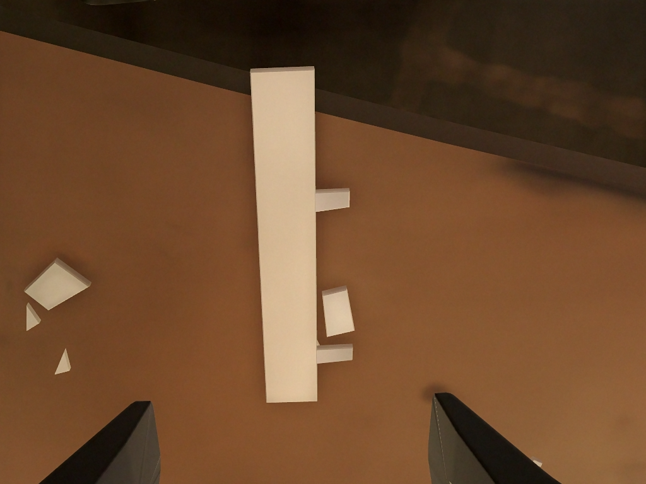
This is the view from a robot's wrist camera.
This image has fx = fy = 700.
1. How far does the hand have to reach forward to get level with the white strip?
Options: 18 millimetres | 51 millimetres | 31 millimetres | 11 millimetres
51 millimetres
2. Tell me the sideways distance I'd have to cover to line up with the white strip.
2 millimetres left
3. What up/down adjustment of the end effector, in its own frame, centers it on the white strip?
19 millimetres up
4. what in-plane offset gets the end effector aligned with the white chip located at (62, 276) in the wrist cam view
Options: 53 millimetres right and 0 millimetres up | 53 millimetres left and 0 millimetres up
53 millimetres left and 0 millimetres up
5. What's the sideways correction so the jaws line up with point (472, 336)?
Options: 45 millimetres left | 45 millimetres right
45 millimetres right
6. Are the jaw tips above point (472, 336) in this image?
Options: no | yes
no
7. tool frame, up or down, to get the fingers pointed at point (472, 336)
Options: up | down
down
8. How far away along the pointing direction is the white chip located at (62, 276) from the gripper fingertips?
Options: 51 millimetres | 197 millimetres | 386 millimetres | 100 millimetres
51 millimetres
